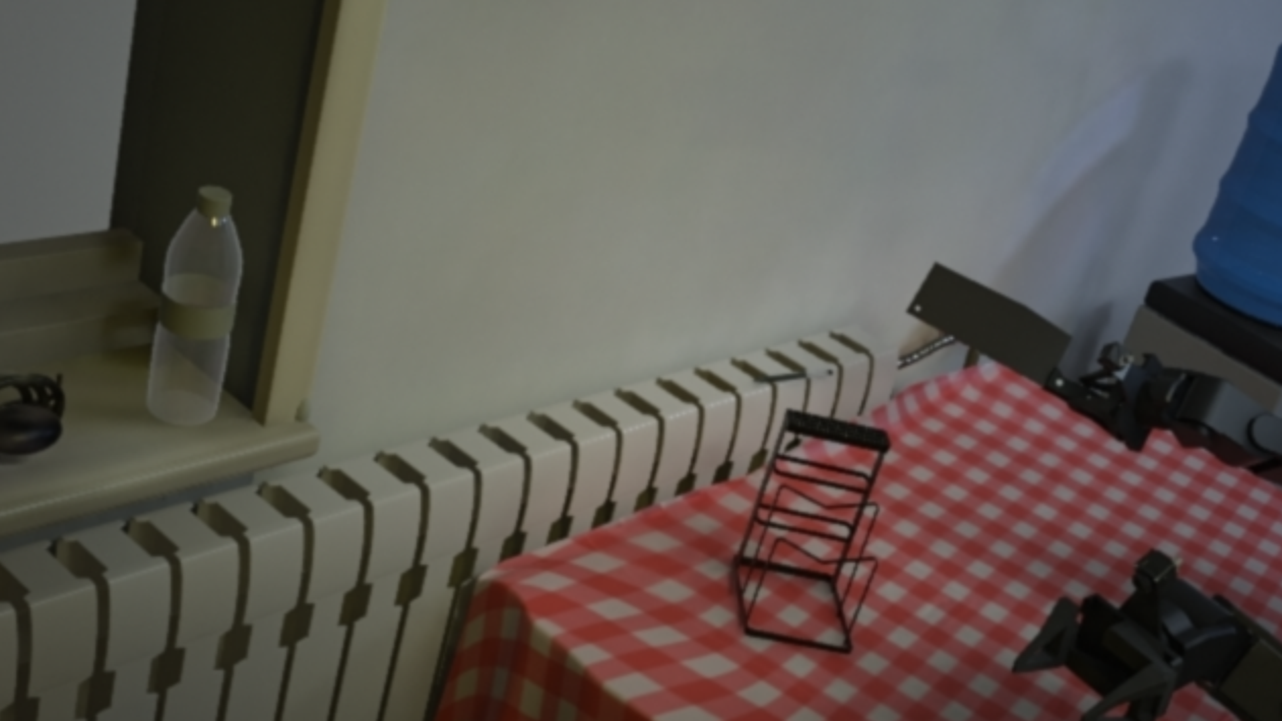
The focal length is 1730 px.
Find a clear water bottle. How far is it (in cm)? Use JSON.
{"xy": [183, 301], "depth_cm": 148.9}
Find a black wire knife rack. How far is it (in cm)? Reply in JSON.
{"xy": [838, 435], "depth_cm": 184.0}
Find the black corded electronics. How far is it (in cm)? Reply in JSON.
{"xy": [37, 427], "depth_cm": 141.2}
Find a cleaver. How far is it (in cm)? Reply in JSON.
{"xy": [1006, 340], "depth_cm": 209.3}
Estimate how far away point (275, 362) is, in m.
1.55
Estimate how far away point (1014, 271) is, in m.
2.67
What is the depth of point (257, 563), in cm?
154.1
